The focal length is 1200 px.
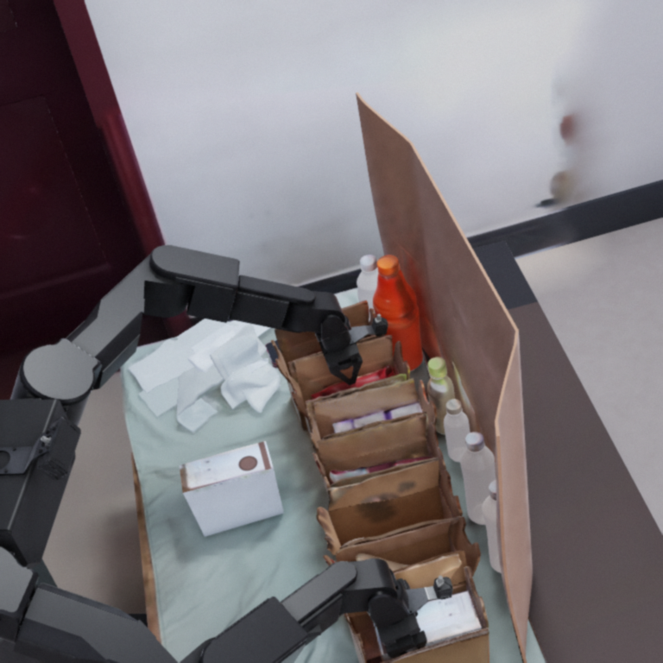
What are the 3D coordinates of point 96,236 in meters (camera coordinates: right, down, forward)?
(-0.689, -0.277, 3.522)

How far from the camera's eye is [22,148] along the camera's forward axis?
3.284 m

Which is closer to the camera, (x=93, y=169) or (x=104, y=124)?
(x=104, y=124)

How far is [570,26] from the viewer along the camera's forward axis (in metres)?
3.174

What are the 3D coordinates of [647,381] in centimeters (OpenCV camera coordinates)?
(83.8, 13.2, 319.2)

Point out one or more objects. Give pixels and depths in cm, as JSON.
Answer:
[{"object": "white carton", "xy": [248, 476], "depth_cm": 230.9}, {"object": "cardboard box", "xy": [325, 430], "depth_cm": 240.4}, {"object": "large cardboard sheet", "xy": [461, 294], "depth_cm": 214.1}]

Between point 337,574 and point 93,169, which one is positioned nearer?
point 337,574

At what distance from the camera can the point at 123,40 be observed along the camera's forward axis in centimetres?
291.4

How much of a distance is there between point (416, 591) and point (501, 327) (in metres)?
0.453

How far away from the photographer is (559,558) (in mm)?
2218

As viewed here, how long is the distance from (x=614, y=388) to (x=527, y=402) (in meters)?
0.760

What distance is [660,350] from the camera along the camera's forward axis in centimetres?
326.6

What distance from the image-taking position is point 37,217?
343.4cm

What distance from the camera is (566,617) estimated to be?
2.126 meters

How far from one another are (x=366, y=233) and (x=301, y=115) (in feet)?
1.480

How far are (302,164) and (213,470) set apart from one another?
1188 mm

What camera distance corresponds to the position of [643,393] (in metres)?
3.163

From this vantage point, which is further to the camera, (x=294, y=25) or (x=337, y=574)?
(x=294, y=25)
